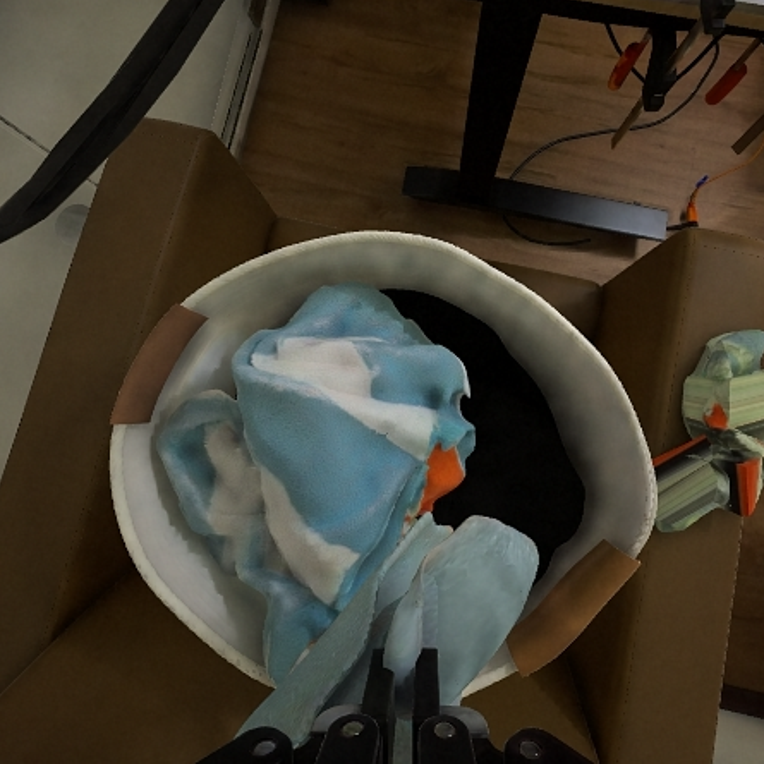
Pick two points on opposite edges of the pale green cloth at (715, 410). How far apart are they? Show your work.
Real size ~ 16.6 cm
Edges: (707, 343), (727, 511)
Apparent size = sqrt((727 - 707)**2 + (511 - 343)**2) = 169 px
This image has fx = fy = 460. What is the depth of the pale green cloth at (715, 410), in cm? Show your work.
Depth = focal length * real size / apparent size = 460 * 16.6 / 169 = 45.2 cm
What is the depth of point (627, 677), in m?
0.451
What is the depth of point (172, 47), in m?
0.108
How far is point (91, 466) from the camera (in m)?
0.480
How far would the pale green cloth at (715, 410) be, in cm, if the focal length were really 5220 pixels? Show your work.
Depth = focal length * real size / apparent size = 5220 * 16.6 / 169 = 512.7 cm
